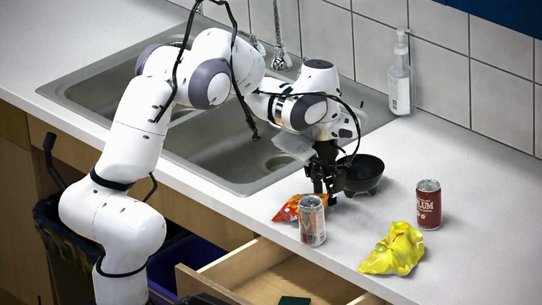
I'd like to know which is nearer the camera: the faucet spout seen at (277,22) or the red soda can seen at (431,222). Reply in plain English.
The red soda can, by the look of it.
How far from the camera would you say the silver soda can seen at (306,209) is? No need to be exact. Reply in plain English.
Its depth is about 4.3 metres.
So how much further back is point (70,77) than point (211,63), then? No need to be exact. Reply in plain English.
Roughly 1.2 metres farther from the camera.
Find the distance between point (440,268) and the camera. No need to be exact. Reply in plain English.
Point (440,268) sits about 4.2 metres away.
How far from the camera would you say the yellow chip bag seen at (406,241) is? No need to be exact. Reply in plain English.
Its depth is about 4.2 metres.
Which is further off, point (42,109) or point (140,78)? Reply in plain English.
Point (42,109) sits farther back.
